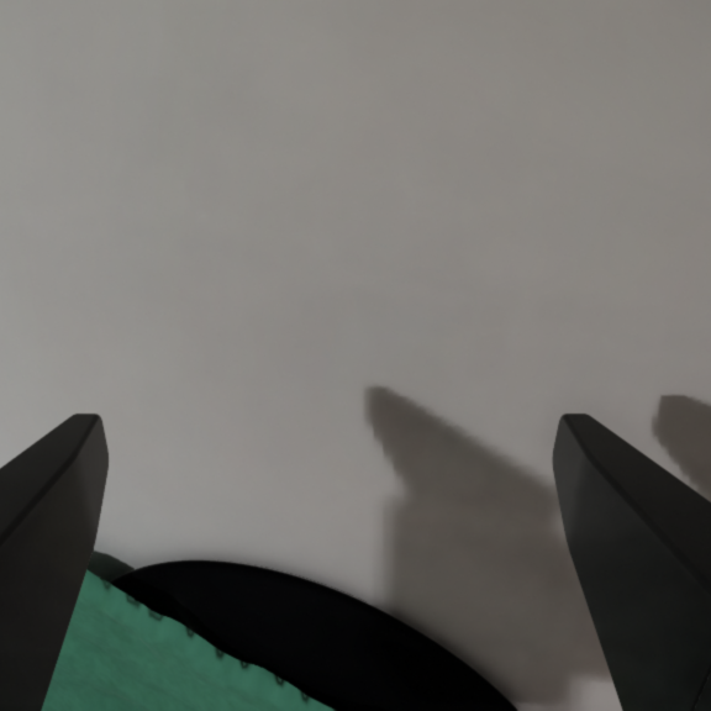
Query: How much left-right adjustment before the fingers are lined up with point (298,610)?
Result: left by 0.3 inches
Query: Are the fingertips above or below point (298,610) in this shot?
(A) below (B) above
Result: B
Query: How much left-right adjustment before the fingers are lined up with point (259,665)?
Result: left by 0.8 inches
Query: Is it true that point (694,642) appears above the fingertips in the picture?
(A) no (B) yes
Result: A
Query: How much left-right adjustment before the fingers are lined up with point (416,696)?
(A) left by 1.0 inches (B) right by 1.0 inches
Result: B
